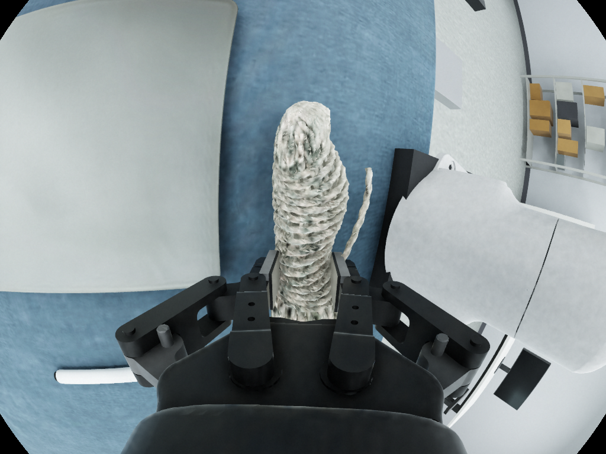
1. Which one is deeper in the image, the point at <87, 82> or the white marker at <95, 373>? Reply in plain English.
My answer is the white marker at <95, 373>.
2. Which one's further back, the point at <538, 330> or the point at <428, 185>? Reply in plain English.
The point at <428, 185>, by depth.
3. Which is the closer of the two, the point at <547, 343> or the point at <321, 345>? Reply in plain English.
The point at <321, 345> is nearer the lens.
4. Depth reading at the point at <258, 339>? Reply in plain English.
It's 2.4 inches away.
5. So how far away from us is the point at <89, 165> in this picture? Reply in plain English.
I'd say 4.2 inches.
